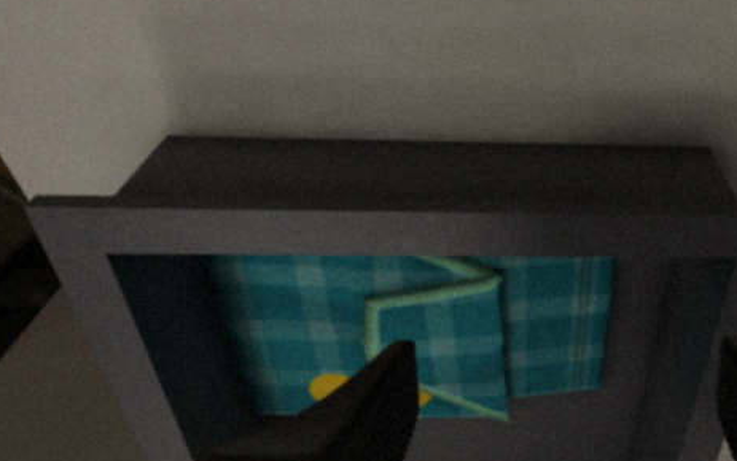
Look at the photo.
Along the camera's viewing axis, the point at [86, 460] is 0.945 metres out.
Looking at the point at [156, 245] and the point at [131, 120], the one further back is the point at [131, 120].
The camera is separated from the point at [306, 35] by 0.295 metres.
